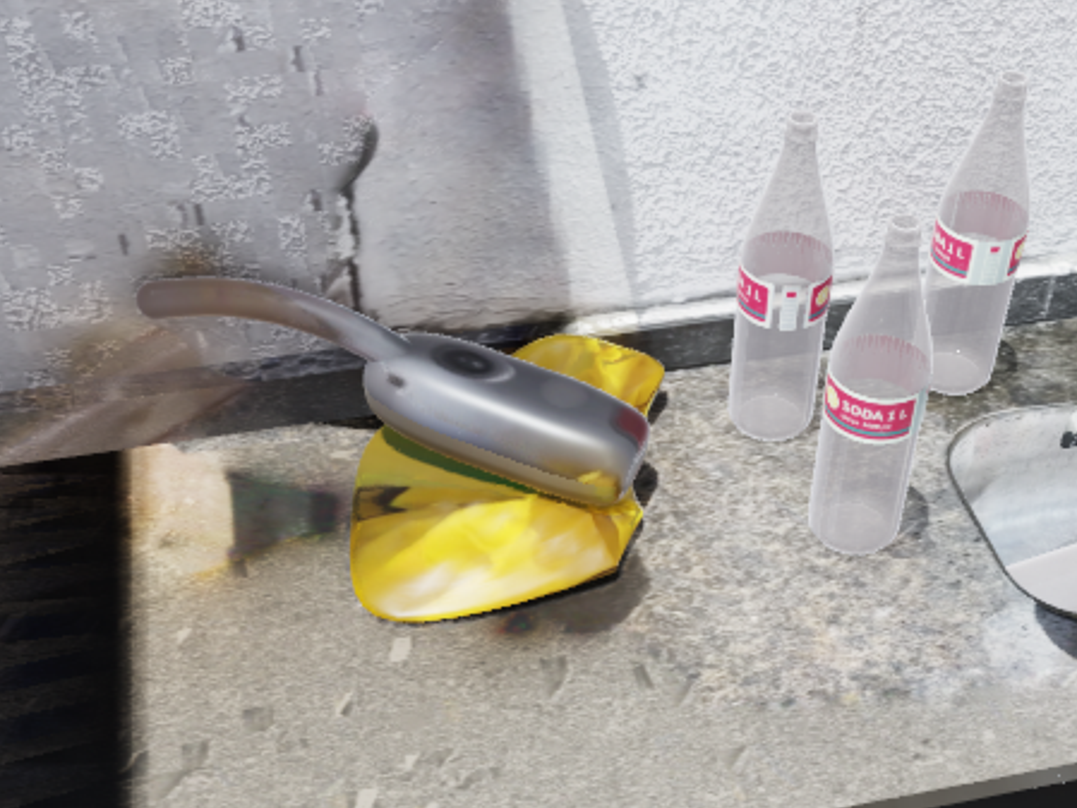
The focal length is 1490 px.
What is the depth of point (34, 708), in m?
1.179
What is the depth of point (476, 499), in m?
1.303
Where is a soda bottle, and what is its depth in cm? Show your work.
Location: (960, 334)
Edges: (939, 392), (1019, 72)
Size in the image = √((1019 − 939)² + (392 − 72)²) = 330 px
True size ≈ 31.6 cm
Depth = focal length × true size ÷ size in the image = 1490 × 31.6 ÷ 330 = 142.7 cm
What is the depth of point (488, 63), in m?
1.231
